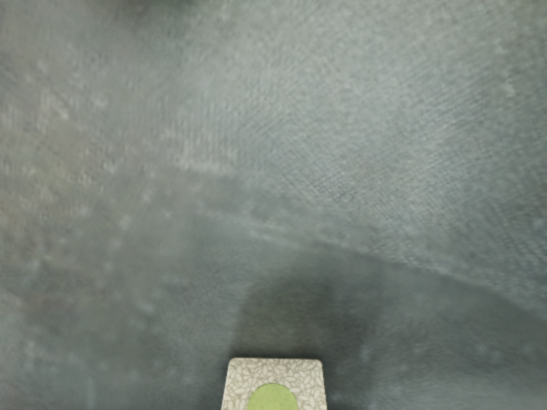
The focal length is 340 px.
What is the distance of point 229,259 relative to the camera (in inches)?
4.59

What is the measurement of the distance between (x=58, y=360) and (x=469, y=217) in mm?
163

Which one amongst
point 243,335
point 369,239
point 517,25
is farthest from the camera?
point 243,335

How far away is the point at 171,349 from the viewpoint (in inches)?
5.40

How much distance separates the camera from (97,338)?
0.14 meters

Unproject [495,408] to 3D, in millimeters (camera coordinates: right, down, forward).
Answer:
(95, 87, 149)

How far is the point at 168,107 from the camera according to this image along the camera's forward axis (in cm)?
9.3

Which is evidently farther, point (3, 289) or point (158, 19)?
point (3, 289)

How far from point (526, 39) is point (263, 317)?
0.384 feet

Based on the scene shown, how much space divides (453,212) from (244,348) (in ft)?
0.30

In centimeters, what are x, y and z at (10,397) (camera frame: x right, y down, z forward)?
(-11.3, 8.2, 15.3)

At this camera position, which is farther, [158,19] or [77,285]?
[77,285]

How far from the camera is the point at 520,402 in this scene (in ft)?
0.48

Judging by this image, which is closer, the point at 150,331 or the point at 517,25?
the point at 517,25

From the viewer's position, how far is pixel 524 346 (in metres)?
0.13

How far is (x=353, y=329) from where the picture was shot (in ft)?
0.43

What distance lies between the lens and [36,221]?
11.2 centimetres

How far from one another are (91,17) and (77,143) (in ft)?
0.12

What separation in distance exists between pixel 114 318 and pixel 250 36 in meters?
0.11

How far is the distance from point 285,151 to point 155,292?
0.07 metres

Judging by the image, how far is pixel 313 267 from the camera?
11.7 centimetres

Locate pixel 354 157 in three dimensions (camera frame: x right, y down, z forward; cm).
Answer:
(2.4, -1.4, 9.9)

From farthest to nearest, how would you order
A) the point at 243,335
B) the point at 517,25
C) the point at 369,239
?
the point at 243,335 → the point at 369,239 → the point at 517,25
